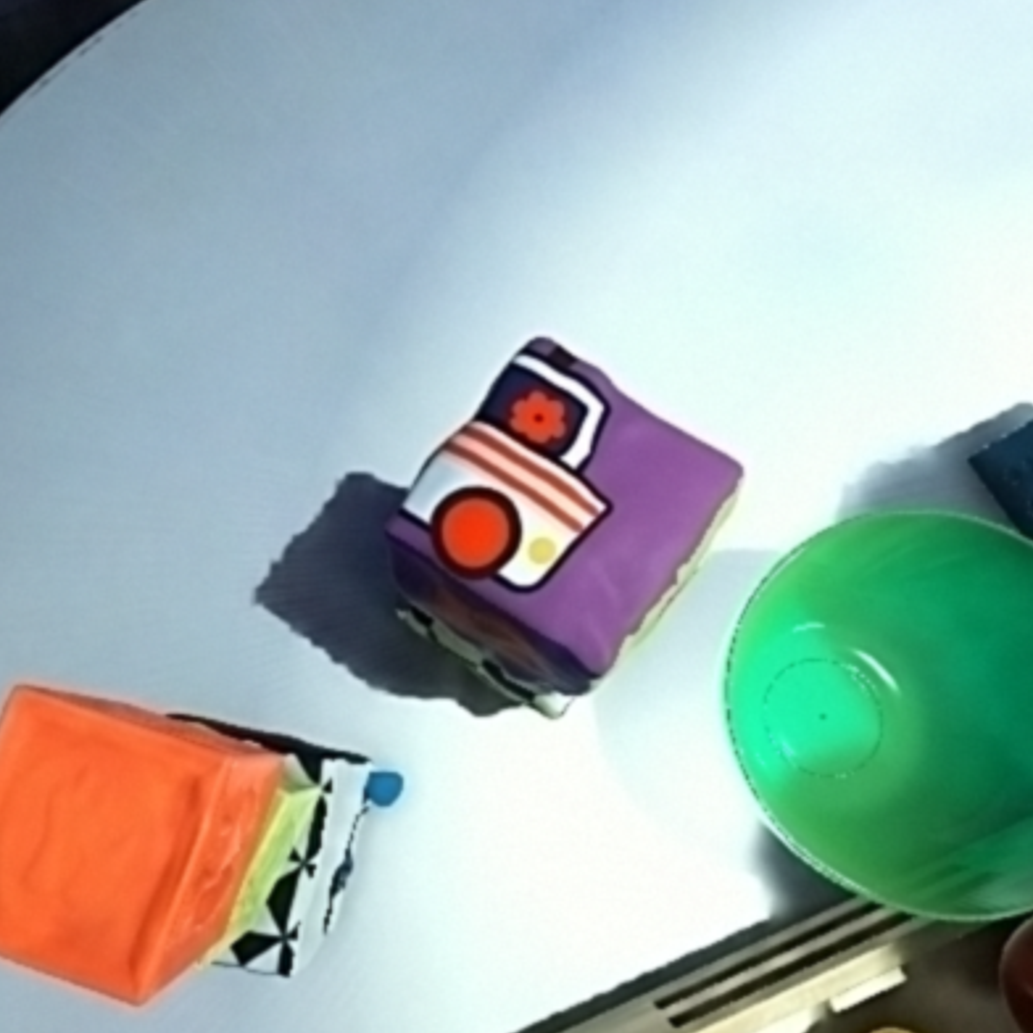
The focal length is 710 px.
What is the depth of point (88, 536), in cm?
37.0
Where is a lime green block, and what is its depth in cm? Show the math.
Pixel: (285, 799)
Endpoints: (225, 948), (304, 777)
Apparent size = sqrt((304 - 225)**2 + (948 - 777)**2) = 188 px
True size ~ 6.0 cm
Depth = focal length * true size / apparent size = 710 * 6.0 / 188 = 22.7 cm
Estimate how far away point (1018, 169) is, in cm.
39.8
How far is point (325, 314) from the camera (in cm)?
39.2
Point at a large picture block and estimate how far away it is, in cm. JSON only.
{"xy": [541, 478], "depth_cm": 19.7}
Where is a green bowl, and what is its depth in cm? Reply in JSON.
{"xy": [928, 791], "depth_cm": 31.9}
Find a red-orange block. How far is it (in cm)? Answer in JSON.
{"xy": [88, 855], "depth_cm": 15.6}
